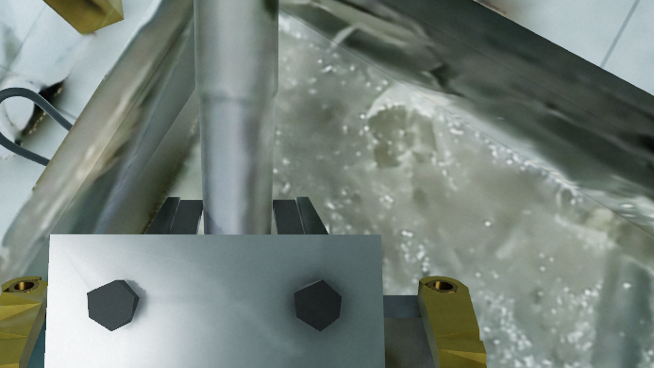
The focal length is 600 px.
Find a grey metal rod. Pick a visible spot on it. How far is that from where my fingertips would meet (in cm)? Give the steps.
Where the fingertips would meet: pixel (238, 229), depth ≈ 20.2 cm
Grey metal rod: pixel (228, 106), depth ≈ 18.3 cm
Ahead = object depth − fingertip depth = 18.3 − 20.2 = -1.9 cm
Right of the fingertips ≈ -0.3 cm
Down from the fingertips ≈ -3.9 cm
Total distance = √(ahead² + right² + down²) = √((-1.9)² + (-0.3)² + (-3.9)²) = 4.3 cm
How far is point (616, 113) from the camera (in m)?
0.21
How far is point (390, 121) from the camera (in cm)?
27.1
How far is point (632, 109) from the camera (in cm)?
20.8
